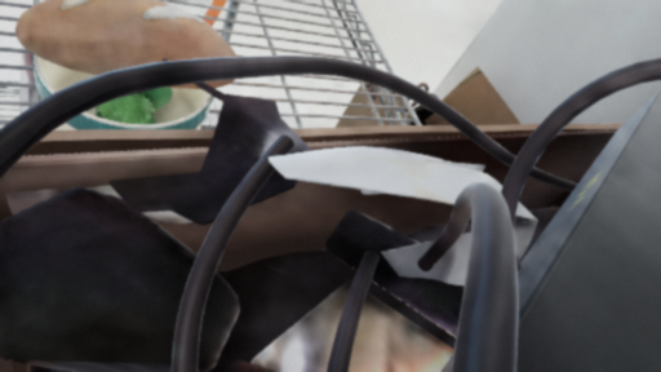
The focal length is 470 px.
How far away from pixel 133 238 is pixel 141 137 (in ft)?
0.104

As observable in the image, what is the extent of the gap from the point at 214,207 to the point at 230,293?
3.0cm

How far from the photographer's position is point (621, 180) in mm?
140

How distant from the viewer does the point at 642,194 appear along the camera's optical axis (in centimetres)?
13.8

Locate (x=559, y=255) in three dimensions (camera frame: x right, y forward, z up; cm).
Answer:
(5.0, 10.2, -1.5)

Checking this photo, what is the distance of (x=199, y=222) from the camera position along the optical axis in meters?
0.121

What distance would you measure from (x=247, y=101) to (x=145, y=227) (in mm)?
52

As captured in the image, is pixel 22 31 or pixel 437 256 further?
pixel 22 31

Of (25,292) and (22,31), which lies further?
(22,31)

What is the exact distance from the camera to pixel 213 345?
0.433ft

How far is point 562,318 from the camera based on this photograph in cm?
8.8

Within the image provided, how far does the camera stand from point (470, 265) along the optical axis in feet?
0.154

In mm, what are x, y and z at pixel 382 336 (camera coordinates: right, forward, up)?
(18, 166, -53)

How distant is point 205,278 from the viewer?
0.099 metres

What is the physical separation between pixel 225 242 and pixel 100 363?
0.137 feet

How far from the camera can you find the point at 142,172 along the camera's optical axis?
137mm

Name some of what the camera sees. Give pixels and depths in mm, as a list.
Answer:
- black cable [180,357]: 91 mm
- white flat strip [417,177]: 128 mm

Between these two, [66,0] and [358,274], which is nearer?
[358,274]
